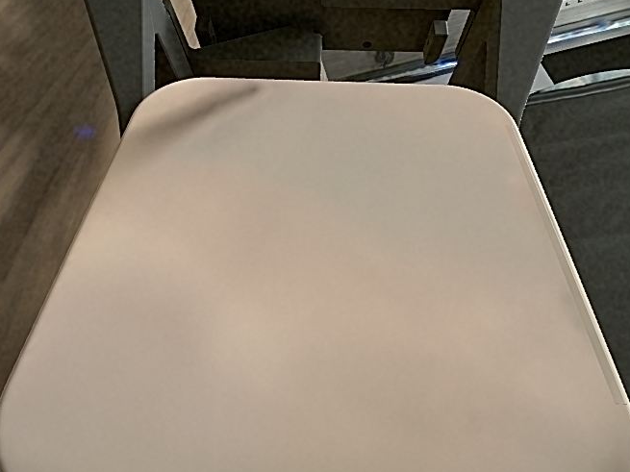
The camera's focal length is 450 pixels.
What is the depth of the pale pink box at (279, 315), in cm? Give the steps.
Physical size ≈ 9.5 cm
Edges: (39, 310), (597, 323)
Size in pixels = √((597 − 39)² + (323 − 310)²) = 558 px
Distance = focal length × physical size / size in pixels = 450 × 9.5 / 558 = 7.7 cm
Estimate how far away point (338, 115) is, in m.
0.11
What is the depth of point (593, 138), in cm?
93.2
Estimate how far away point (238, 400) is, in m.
0.07
